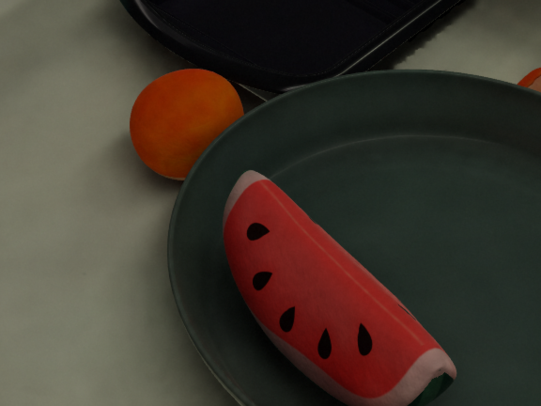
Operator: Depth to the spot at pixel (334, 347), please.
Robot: 54.5 centimeters.
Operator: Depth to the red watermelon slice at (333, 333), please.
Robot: 54.6 centimeters.
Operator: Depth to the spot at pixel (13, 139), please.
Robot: 69.0 centimeters.
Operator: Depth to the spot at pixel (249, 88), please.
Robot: 71.9 centimeters.
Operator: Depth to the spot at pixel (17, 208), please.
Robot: 65.6 centimeters.
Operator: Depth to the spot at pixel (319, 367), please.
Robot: 55.2 centimeters.
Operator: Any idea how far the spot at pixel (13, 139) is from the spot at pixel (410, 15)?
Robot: 22.0 centimeters.
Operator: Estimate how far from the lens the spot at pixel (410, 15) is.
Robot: 72.9 centimeters.
